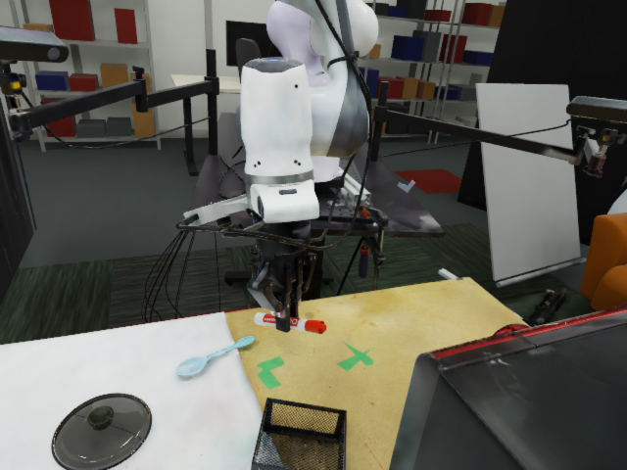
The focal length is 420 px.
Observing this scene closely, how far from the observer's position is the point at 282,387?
67.3 centimetres

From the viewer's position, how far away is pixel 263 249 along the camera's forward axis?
0.54 m

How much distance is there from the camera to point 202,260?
7.779 feet

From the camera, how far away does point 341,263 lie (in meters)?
2.46

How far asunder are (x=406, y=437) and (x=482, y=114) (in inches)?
79.36

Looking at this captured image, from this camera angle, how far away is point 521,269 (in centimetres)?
223.4

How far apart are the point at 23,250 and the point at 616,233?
2.74 meters

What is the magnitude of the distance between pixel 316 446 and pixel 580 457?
0.38 metres

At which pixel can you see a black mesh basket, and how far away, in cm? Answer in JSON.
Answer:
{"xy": [285, 430], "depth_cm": 59.5}

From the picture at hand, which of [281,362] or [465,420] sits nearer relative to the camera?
[465,420]

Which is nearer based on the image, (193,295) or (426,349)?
(426,349)

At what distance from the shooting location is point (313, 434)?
594 mm

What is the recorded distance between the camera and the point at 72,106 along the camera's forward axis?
2.409 ft

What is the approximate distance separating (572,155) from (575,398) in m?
0.94

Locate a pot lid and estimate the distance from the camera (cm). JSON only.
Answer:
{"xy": [108, 438], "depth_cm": 54.7}

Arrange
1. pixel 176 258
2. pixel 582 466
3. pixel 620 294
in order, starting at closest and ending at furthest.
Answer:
pixel 582 466 < pixel 620 294 < pixel 176 258

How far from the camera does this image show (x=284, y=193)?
0.48 metres

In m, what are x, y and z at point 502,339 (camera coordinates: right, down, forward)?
(0.167, 0.092, 0.370)

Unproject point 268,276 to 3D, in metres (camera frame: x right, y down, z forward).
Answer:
(-0.058, 0.054, 0.542)
